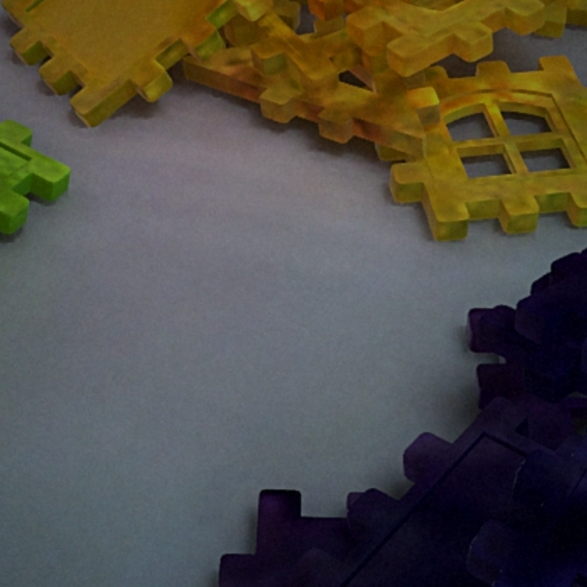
Prompt: Give me the range from the camera to the yellow window tile seen at 452,190. Use mm.
Response: ~298 mm

Prompt: Which object, the spot at 484,84 or the spot at 400,580, has more distance to the camera?
Response: The spot at 484,84

Prompt: depth of the spot at 565,385
Use mm.
Response: ~231 mm

Prompt: Tell me the distance from the camera to the spot at 430,46. Use mm.
Response: ~307 mm

Prompt: Tell me how far into the scene the spot at 264,501 sits, measured from the camera. Use mm.
Response: ~238 mm

Prompt: Work out how far the spot at 264,501 is from the yellow window tile seen at 452,190. Use mm.
Response: ~89 mm

Prompt: More than 100 mm between the camera and the spot at 562,103?
Response: Yes

